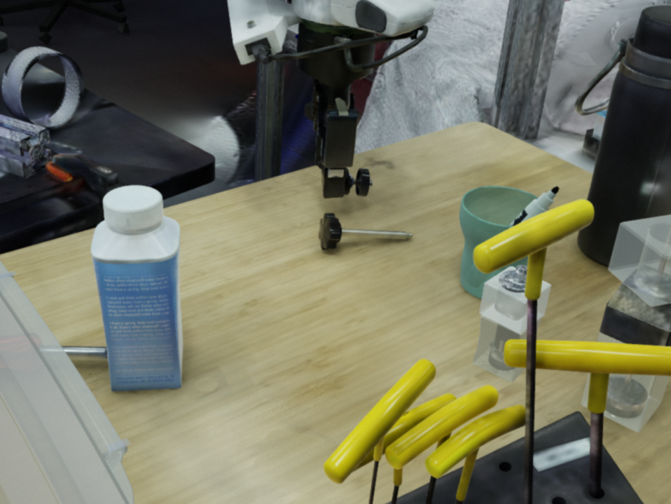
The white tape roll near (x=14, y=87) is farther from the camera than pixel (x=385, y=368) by 343mm.
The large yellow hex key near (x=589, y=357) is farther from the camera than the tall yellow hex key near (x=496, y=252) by 59mm.
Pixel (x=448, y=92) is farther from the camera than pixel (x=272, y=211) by 328mm.
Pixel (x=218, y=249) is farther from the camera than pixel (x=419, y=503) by 289mm.
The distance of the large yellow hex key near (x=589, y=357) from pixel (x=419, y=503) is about 145mm.
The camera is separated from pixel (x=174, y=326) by 601mm.
